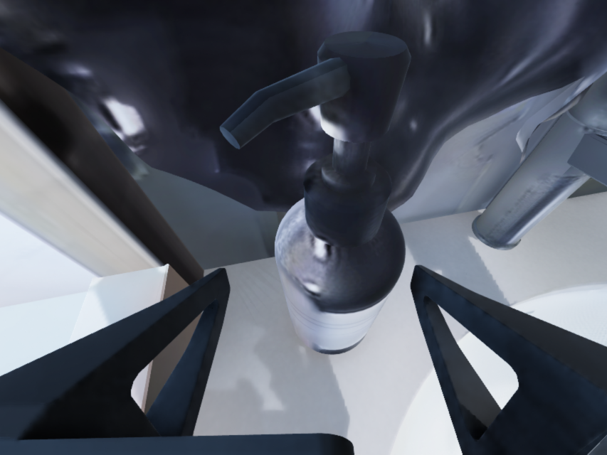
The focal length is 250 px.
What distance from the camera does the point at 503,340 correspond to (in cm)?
6.1

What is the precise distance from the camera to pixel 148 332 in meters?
0.068

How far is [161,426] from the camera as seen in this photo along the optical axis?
0.278ft

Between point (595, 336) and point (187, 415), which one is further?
point (595, 336)

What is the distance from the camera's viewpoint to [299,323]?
0.141 m

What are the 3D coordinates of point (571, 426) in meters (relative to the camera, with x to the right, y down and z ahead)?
(0.053, 0.039, 0.045)

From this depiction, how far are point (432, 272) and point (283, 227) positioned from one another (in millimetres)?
66

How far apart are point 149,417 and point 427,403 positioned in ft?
0.791

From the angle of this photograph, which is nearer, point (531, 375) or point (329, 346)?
point (531, 375)

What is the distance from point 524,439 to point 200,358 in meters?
0.101

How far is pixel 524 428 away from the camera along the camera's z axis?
5.6 centimetres

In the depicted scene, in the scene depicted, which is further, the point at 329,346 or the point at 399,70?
the point at 329,346

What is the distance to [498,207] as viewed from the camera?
200 mm

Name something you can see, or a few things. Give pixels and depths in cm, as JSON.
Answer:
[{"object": "dark pump bottle", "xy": [313, 273], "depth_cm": 9.3}]

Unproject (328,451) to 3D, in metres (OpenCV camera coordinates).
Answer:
(0.004, 0.033, 0.036)

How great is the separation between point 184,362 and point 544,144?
0.244 m

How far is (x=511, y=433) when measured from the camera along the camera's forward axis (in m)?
0.060

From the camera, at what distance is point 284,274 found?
0.339 ft
